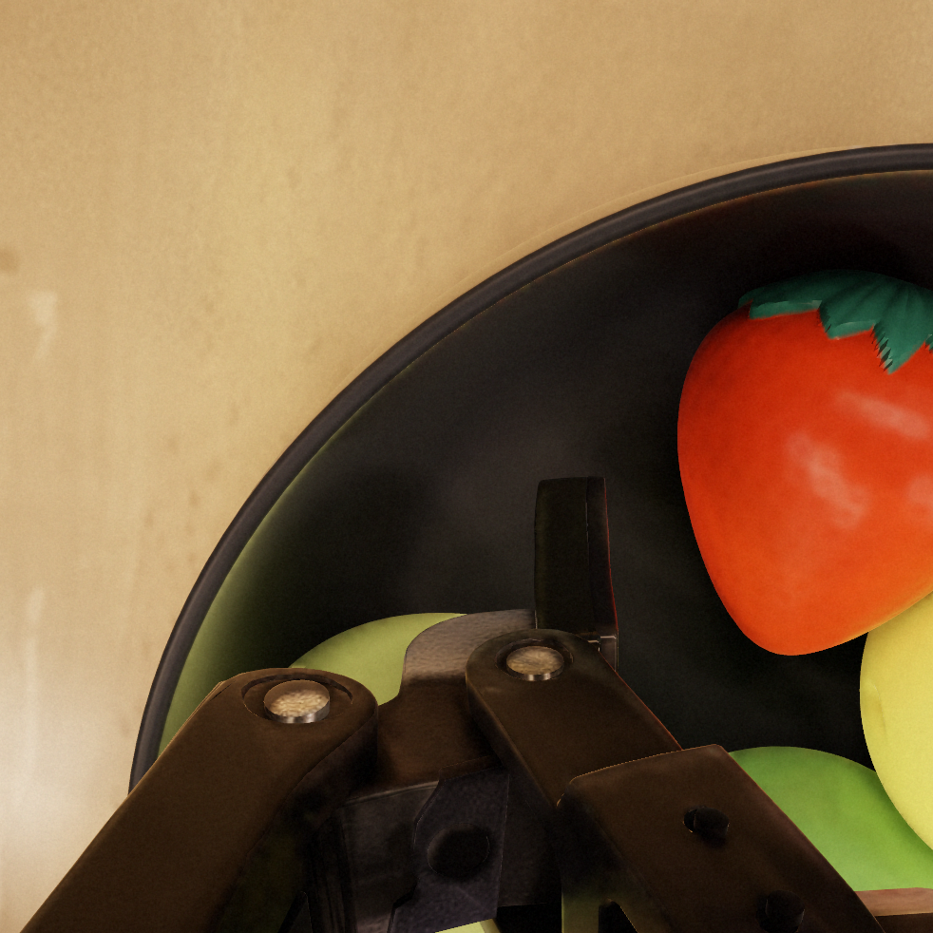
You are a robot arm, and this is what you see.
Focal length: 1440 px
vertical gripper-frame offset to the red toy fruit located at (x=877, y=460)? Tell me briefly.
Looks like 0.8 centimeters up.
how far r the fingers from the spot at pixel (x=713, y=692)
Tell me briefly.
It measures 7.1 centimeters.
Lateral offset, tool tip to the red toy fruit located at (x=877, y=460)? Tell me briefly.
Looks like 0.7 centimeters right.
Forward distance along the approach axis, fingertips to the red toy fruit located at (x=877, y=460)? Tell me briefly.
Estimated 0.7 centimeters.
